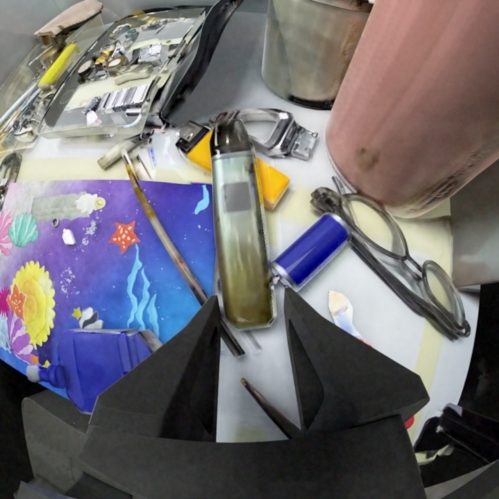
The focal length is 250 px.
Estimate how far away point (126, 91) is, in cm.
14.2
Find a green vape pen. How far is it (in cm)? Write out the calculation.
Location: (237, 231)
Edges: (214, 227), (265, 220)
Span in pixels = √((265 − 214)² + (227 − 220)²) = 51 px
Physical span ≈ 2.6 cm
Depth = focal length × physical span ÷ span in pixels = 250 × 2.6 ÷ 51 = 12.7 cm
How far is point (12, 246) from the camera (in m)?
0.13
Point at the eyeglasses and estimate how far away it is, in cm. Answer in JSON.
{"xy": [323, 199], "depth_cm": 13.3}
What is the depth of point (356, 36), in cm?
9.3
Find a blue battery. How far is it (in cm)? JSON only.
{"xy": [310, 255], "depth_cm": 11.9}
